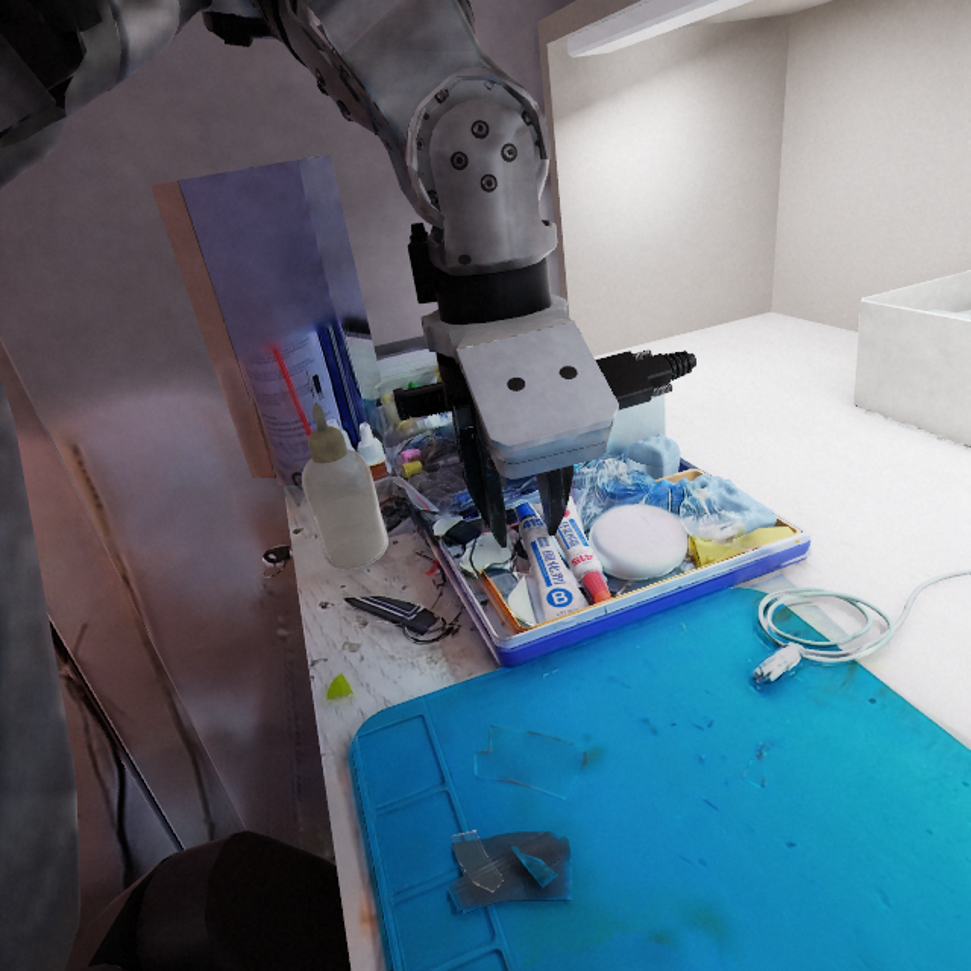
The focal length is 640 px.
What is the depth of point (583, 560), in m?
0.314
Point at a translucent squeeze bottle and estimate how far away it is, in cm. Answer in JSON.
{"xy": [358, 513], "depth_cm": 35.8}
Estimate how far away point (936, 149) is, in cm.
49.6
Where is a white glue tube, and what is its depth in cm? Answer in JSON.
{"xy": [562, 589], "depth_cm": 30.6}
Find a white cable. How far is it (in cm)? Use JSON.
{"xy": [769, 665], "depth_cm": 25.5}
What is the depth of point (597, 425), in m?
0.215
